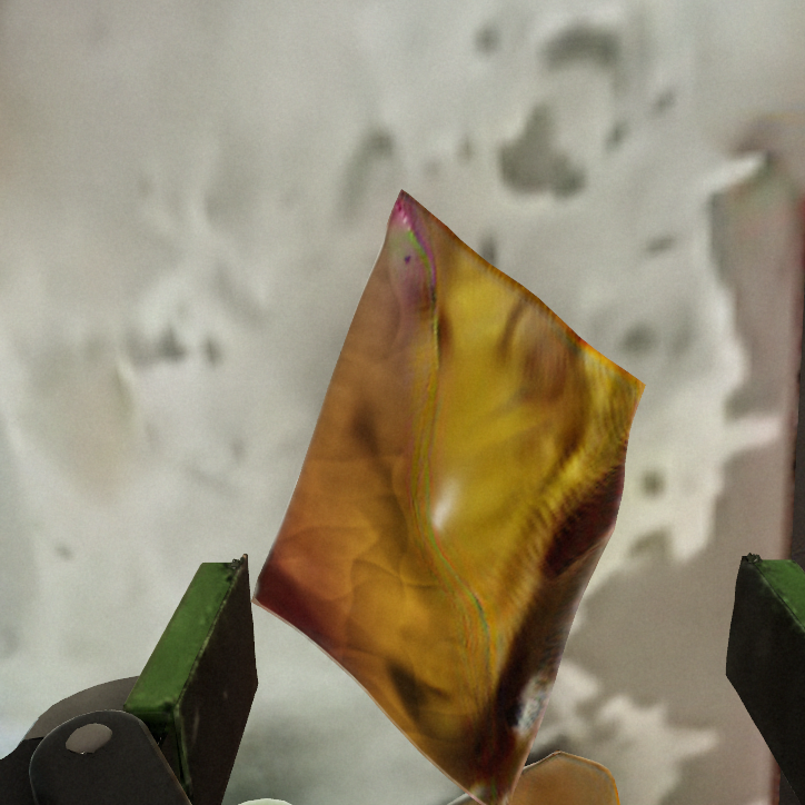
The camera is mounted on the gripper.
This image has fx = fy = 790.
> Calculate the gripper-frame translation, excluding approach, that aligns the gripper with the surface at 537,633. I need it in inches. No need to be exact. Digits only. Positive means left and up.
[0, -1]
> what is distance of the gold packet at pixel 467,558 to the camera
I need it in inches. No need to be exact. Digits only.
6
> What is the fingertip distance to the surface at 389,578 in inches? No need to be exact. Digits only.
1
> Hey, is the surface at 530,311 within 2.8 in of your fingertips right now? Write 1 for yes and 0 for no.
1
